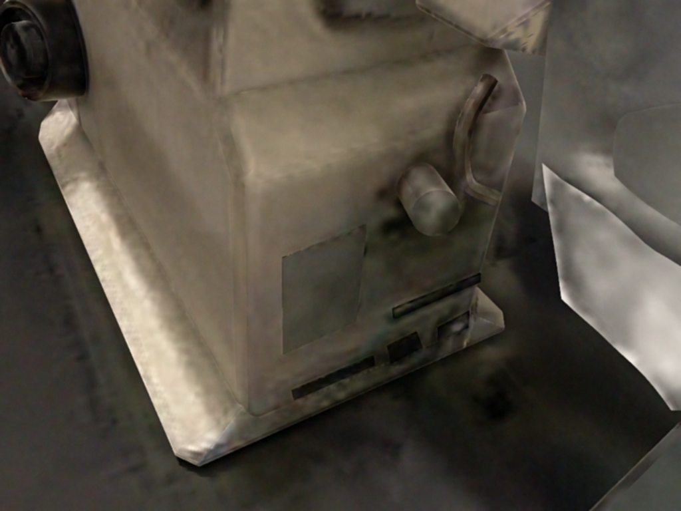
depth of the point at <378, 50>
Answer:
17.6 cm.
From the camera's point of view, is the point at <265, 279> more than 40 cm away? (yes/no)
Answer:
No.
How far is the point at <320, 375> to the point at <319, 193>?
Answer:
7.8 cm.
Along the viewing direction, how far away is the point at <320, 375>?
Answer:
22.4 cm.
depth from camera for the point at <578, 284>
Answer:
7.8 cm.
